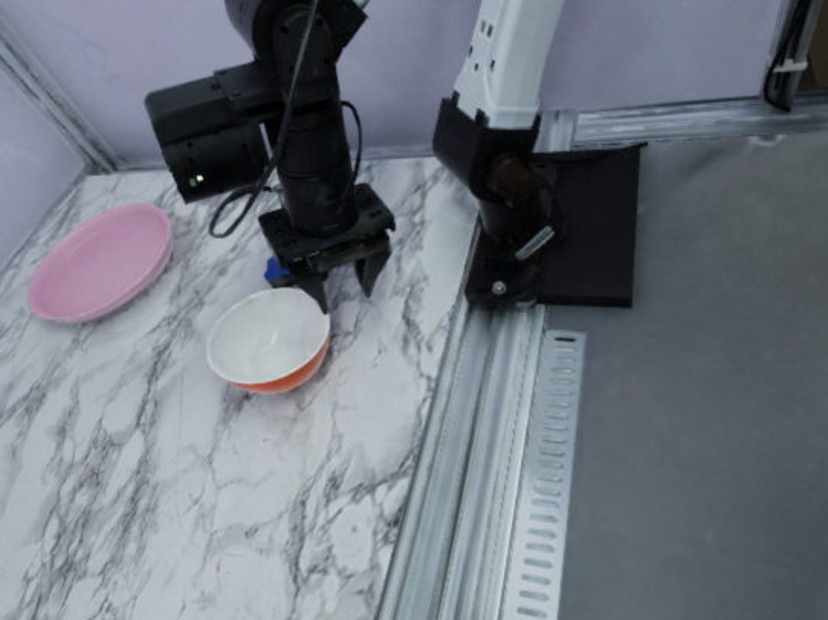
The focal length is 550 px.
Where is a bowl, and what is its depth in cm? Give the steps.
Pixel: (251, 339)
Endpoints: (206, 341), (328, 341)
Size in pixels = 328 - 206 = 122 px
Physical size: about 11.9 cm
Depth = focal length * physical size / size in pixels = 550 * 11.9 / 122 = 53.6 cm
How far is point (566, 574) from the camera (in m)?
0.395
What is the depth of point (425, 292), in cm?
58.0
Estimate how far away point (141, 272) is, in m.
0.716
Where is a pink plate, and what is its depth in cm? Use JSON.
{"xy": [78, 295], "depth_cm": 72.1}
